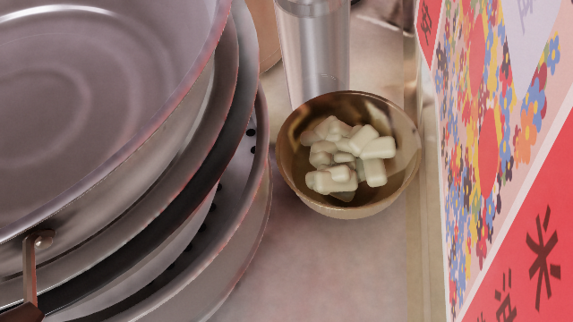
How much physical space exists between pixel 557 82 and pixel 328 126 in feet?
1.053

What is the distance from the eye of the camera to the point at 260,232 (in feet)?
1.295

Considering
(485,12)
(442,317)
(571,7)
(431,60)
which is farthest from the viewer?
(431,60)

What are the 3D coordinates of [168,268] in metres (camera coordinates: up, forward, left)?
(-0.071, 0.372, 0.077)

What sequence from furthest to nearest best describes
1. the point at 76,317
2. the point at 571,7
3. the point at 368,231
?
the point at 368,231, the point at 76,317, the point at 571,7

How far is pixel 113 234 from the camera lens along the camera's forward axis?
9.59 inches

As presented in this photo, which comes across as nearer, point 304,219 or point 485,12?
point 485,12

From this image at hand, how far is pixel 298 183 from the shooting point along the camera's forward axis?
0.502 m

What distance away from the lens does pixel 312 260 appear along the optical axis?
48.3 centimetres

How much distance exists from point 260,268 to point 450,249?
180 millimetres

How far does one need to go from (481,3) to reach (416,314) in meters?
0.258

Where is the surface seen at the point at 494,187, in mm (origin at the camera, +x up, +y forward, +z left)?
(-12, 247, -91)

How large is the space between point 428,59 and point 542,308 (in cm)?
32.0

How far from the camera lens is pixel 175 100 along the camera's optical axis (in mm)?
210

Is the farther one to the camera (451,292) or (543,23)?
(451,292)

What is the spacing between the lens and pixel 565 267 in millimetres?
159

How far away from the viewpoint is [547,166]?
0.177 m

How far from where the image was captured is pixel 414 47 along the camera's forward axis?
59.7 cm

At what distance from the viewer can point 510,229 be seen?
219 millimetres

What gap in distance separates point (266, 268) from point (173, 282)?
0.584 feet

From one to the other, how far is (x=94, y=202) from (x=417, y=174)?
1.157 feet

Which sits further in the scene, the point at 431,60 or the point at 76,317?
the point at 431,60

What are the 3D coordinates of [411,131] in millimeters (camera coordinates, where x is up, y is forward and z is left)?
(26, 482, -106)
